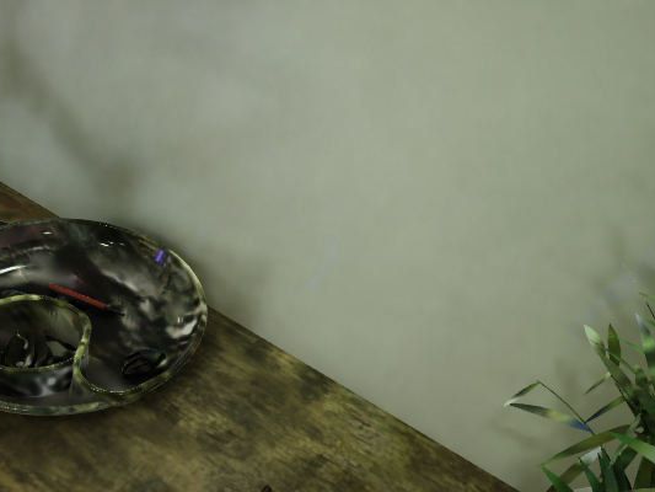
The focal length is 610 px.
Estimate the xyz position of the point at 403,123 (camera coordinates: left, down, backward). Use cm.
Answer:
(-6.8, -11.0, -54.6)

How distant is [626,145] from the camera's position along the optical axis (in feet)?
1.568

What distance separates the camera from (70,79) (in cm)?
69.6

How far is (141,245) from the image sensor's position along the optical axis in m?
0.710

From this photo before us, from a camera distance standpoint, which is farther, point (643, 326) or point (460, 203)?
point (460, 203)

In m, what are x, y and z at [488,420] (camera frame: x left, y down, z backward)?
(-0.163, 0.176, -0.620)

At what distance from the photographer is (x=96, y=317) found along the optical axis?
0.641 m

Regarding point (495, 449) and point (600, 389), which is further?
point (495, 449)

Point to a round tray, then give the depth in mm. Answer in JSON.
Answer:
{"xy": [137, 278], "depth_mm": 698}

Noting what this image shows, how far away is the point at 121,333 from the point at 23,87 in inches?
13.53

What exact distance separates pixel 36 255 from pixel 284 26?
0.378 m

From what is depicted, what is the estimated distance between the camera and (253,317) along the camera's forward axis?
0.707m

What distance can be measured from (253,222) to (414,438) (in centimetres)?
28.8

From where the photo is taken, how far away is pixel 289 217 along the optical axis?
635mm

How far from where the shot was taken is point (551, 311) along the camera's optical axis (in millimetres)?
551

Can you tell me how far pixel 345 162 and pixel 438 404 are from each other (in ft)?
0.887

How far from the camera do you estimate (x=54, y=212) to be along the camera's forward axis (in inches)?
31.14

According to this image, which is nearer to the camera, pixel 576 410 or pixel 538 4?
pixel 538 4
